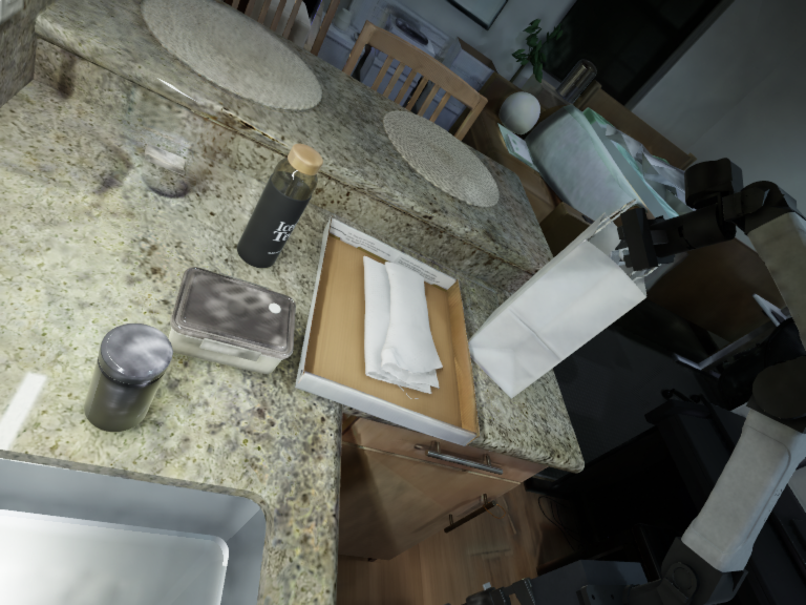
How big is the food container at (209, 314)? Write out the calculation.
Real size ≈ 16.3 cm
Edges: (174, 307), (293, 335)
Size in the image = √((293 − 174)² + (335 − 307)²) = 122 px
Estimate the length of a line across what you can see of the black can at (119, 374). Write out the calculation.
Real size ≈ 6.8 cm
Edges: (95, 363), (156, 392)
Size in the image = √((156 − 95)² + (392 − 363)²) = 68 px
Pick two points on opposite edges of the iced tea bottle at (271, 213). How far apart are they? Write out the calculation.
Real size ≈ 6.8 cm
Edges: (256, 204), (294, 226)
Size in the image = √((294 − 256)² + (226 − 204)²) = 44 px
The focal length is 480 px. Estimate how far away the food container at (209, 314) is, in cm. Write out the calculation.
Distance from the camera = focal length × real size ÷ size in the image = 480 × 16.3 ÷ 122 = 64.1 cm
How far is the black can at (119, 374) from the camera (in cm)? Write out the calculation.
Distance from the camera = focal length × real size ÷ size in the image = 480 × 6.8 ÷ 68 = 48.0 cm
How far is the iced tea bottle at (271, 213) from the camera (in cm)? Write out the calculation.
Distance from the camera = focal length × real size ÷ size in the image = 480 × 6.8 ÷ 44 = 74.2 cm
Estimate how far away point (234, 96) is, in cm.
93.4
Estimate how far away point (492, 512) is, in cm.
191.8
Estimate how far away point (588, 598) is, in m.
0.642
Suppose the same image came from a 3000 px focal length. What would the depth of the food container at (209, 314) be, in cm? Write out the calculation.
Distance from the camera = focal length × real size ÷ size in the image = 3000 × 16.3 ÷ 122 = 400.8 cm
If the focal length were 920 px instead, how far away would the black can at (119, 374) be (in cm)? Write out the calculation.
Distance from the camera = focal length × real size ÷ size in the image = 920 × 6.8 ÷ 68 = 92.0 cm
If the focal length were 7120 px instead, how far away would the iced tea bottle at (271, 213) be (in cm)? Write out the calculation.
Distance from the camera = focal length × real size ÷ size in the image = 7120 × 6.8 ÷ 44 = 1100.4 cm
